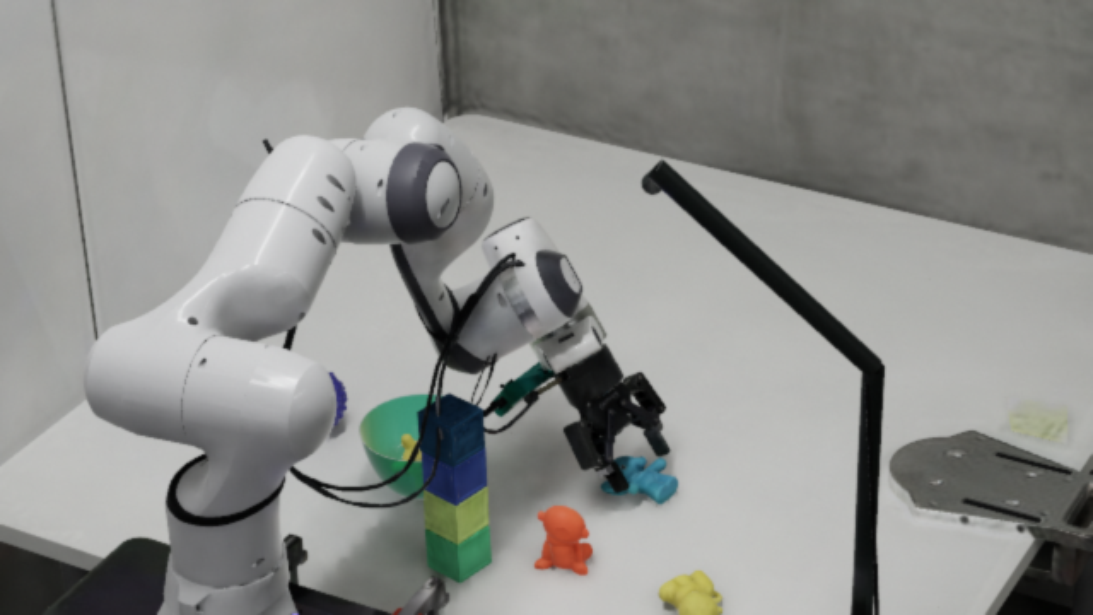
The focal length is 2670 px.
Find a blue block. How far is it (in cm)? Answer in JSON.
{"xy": [448, 486], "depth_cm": 306.4}
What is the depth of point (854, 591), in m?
2.710
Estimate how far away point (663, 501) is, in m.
3.246
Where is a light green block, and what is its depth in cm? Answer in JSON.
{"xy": [453, 521], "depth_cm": 308.2}
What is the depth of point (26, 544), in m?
3.244
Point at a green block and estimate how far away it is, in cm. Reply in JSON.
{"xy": [480, 557], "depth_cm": 313.3}
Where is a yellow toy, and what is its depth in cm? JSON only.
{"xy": [680, 588], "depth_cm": 304.9}
